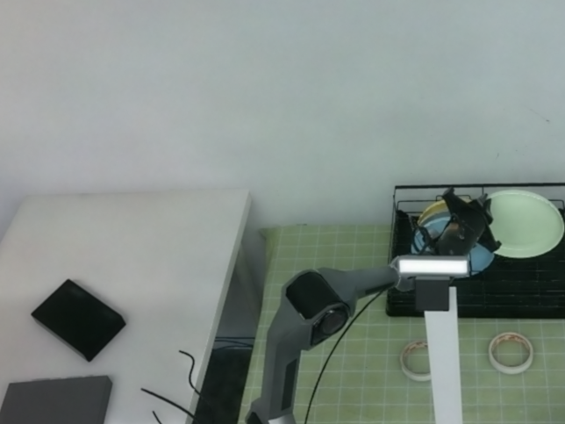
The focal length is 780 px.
1. Hey, how wide's the black box located at (65,320)? In m, please.
Around 0.12 m
2. What is the direct line distance between the black box located at (65,320) and the grey box located at (25,420)? In m, please.
Around 0.24 m
3. What's the camera's distance to the black dish rack located at (525,184)? In m, please.
Around 1.81 m
